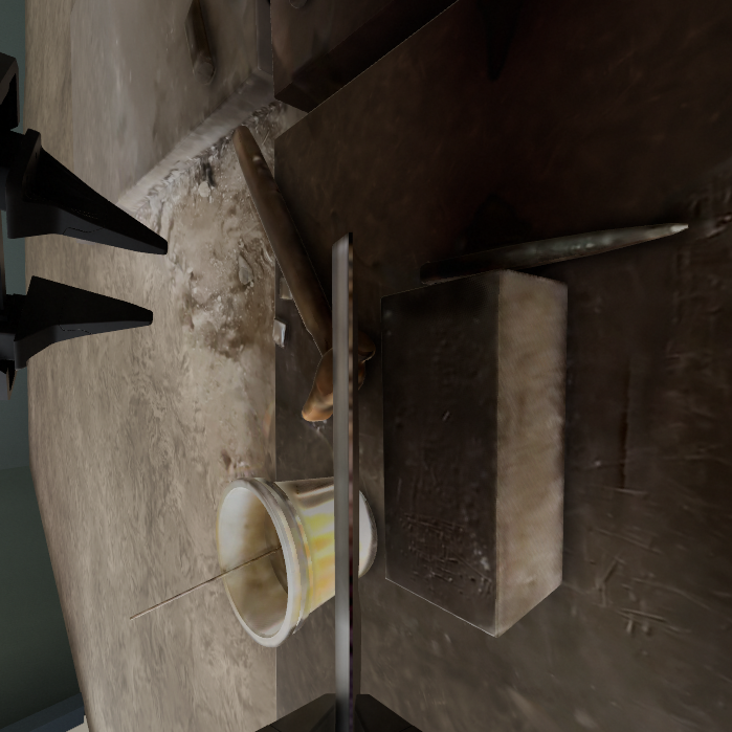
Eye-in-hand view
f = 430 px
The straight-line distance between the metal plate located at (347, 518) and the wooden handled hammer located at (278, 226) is 33.3 cm.
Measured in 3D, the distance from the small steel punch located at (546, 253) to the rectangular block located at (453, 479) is 11.9 cm.
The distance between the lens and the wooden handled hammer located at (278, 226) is 37.5 cm.
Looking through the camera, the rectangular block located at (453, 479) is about 19.3 cm away.
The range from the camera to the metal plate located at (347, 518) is 8.7 cm.
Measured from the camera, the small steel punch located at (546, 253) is 21.4 cm away.
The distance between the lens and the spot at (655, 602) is 19.2 cm.
